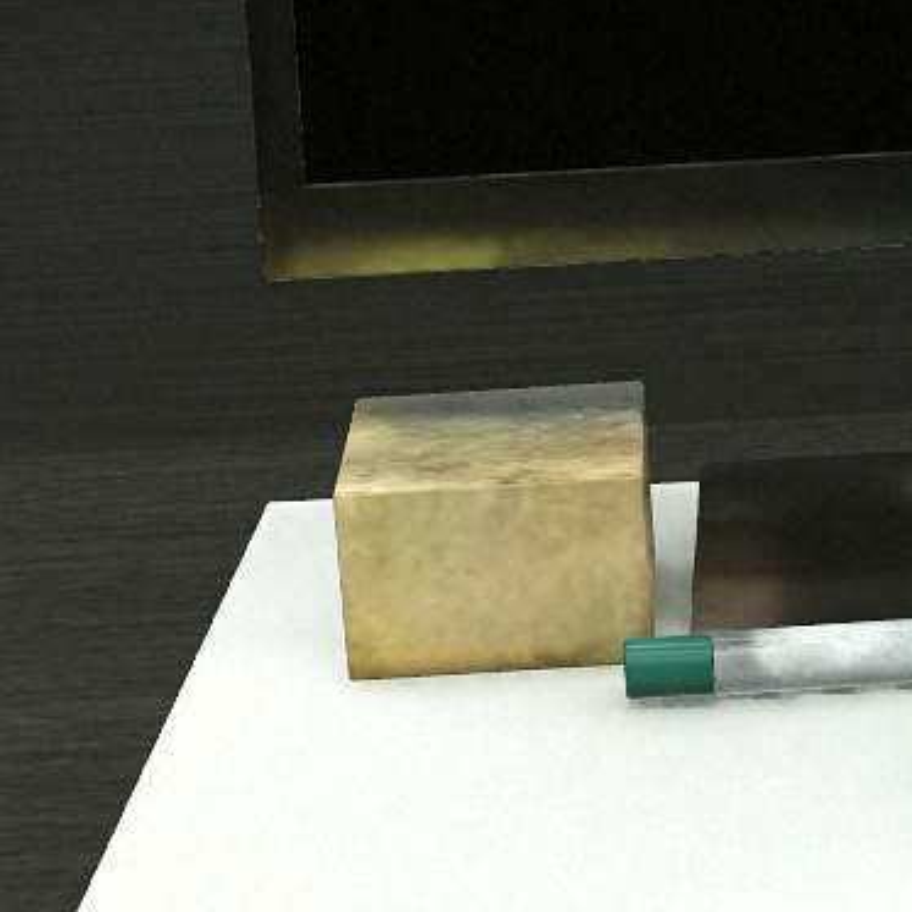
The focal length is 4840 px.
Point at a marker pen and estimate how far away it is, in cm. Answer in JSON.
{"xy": [898, 641], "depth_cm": 137.0}
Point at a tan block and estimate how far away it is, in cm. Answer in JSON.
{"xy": [424, 517], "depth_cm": 140.2}
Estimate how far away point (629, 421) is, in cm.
145.6
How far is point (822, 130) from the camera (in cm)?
137.5
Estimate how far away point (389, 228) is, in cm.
137.7
